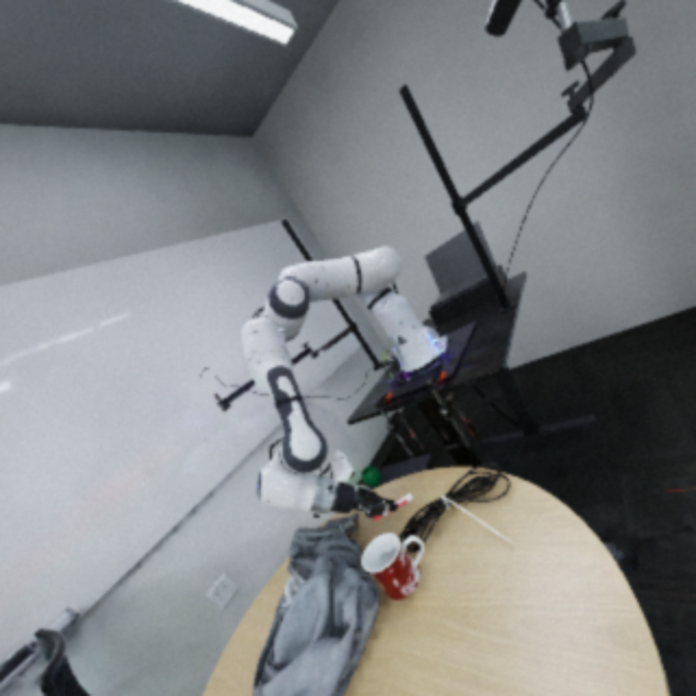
**Let me know the depth of the red mug seen at (375, 560).**
That's 0.63 m.

**Relative to the camera, is the black coiled cable seen at (470, 488) farther off than the spot at (592, 451)? Write 1 for yes and 0 for no.**
0

**Please determine whether the spot at (309, 364) is closer to the camera than the spot at (629, 475). Write 1 for yes and 0 for no.**
0

**Figure out whether the spot at (442, 460) or the spot at (377, 651) is nearer the camera.**
It looks like the spot at (377, 651) is nearer.

**What is the direct line distance between the spot at (377, 651) and the black coiled cable seen at (470, 488)?**
Just about 0.39 m.

**Please determine how far apart the red mug seen at (375, 560) and the spot at (442, 460) are.**
Around 1.72 m, point to point.

